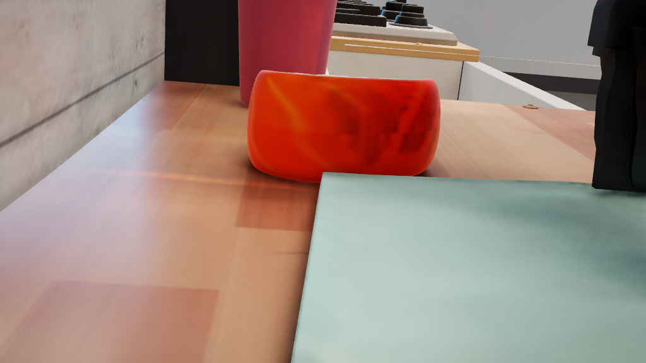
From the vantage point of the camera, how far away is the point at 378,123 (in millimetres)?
180

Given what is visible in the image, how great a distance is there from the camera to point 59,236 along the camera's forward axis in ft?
0.431

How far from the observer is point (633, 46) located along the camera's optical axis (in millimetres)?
161

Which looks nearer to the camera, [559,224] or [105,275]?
[105,275]

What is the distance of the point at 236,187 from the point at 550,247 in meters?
0.078

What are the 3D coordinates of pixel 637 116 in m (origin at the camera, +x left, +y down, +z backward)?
(-0.077, -0.016, -0.164)

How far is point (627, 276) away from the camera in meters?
0.122

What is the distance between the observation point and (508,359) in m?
0.091

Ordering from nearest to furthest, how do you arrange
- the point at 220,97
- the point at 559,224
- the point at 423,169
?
the point at 559,224, the point at 423,169, the point at 220,97

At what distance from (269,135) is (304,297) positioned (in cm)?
8.3

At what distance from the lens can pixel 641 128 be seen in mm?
164

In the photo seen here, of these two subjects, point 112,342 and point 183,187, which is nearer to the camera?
point 112,342

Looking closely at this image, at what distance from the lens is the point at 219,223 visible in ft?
0.479

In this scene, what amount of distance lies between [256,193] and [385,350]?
0.084 meters

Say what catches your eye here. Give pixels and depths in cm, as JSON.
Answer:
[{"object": "knob", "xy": [411, 13], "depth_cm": 71.4}]

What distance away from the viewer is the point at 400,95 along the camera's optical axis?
0.599ft

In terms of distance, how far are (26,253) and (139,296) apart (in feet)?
0.090

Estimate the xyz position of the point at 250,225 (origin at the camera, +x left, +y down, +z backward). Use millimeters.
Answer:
(16, 10, -146)
